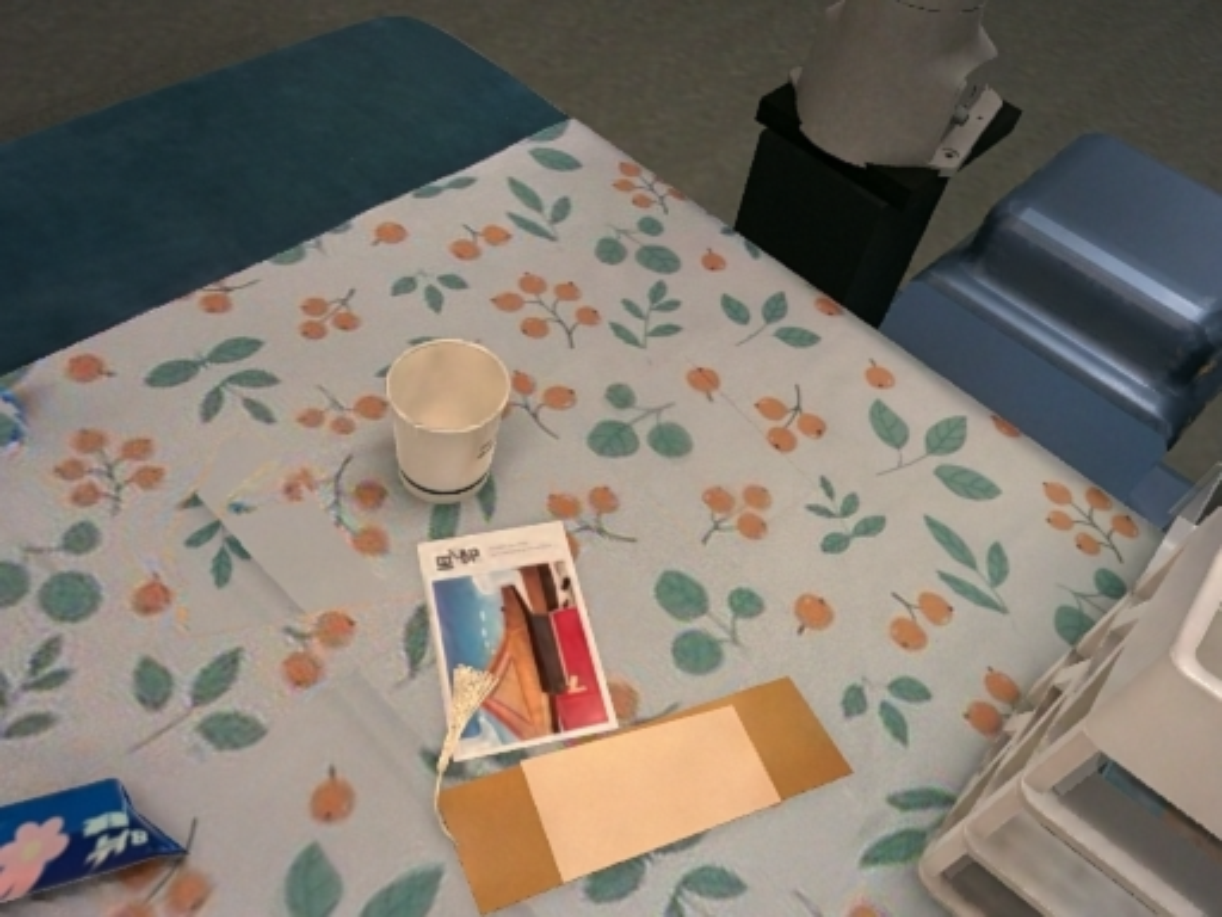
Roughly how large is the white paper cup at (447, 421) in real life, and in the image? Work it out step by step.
True span ≈ 10.3 cm
Edge pixels: (447, 339), (447, 503)
Span in the image = 503 − 339 = 164 px
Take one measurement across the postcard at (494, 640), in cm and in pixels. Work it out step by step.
True span ≈ 9.2 cm
Edge pixels: (434, 653), (589, 622)
Span in the image = √((589 − 434)² + (653 − 622)²) = 158 px
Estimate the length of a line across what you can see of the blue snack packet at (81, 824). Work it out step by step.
True span ≈ 4.1 cm
Edge pixels: (72, 788), (95, 876)
Span in the image = √((95 − 72)² + (876 − 788)²) = 91 px
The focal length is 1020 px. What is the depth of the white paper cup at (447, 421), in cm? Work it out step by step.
Depth = focal length × true span ÷ span in the image = 1020 × 10.3 ÷ 164 = 64.1 cm
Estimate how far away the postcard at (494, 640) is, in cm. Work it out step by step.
Depth = focal length × true span ÷ span in the image = 1020 × 9.2 ÷ 158 = 59.4 cm
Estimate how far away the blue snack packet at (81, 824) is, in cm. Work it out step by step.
Depth = focal length × true span ÷ span in the image = 1020 × 4.1 ÷ 91 = 46.0 cm
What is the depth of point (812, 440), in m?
0.72
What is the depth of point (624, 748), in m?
0.56
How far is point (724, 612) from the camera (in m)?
0.63
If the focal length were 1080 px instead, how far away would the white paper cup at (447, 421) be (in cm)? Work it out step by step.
Depth = focal length × true span ÷ span in the image = 1080 × 10.3 ÷ 164 = 67.8 cm
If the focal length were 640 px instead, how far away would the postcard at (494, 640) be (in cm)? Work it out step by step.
Depth = focal length × true span ÷ span in the image = 640 × 9.2 ÷ 158 = 37.3 cm
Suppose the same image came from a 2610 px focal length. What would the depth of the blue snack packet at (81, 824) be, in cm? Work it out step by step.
Depth = focal length × true span ÷ span in the image = 2610 × 4.1 ÷ 91 = 117.6 cm
